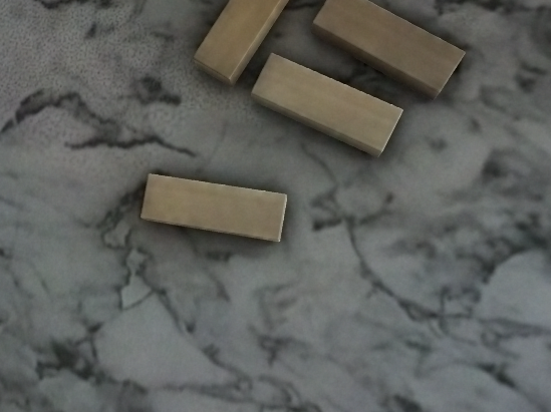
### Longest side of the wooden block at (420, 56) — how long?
3.0 in.

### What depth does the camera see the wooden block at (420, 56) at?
12.1 in.

